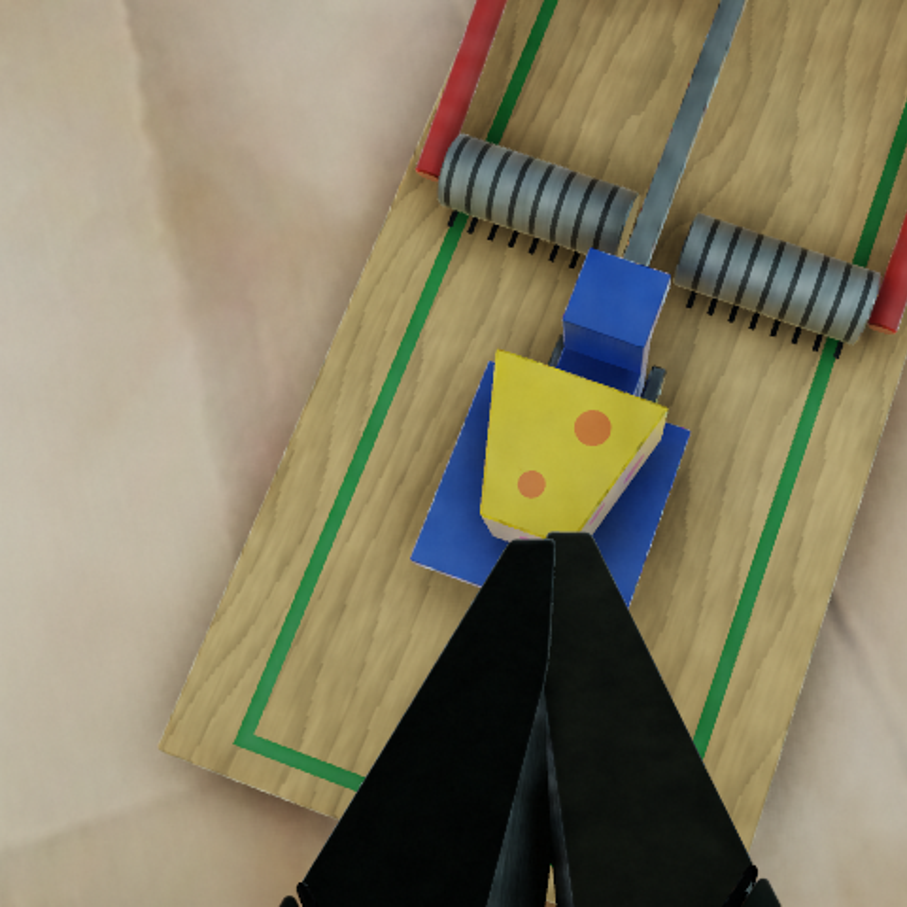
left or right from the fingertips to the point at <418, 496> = left
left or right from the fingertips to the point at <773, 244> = right
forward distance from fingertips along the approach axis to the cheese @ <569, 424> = 3 cm
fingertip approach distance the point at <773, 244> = 7 cm
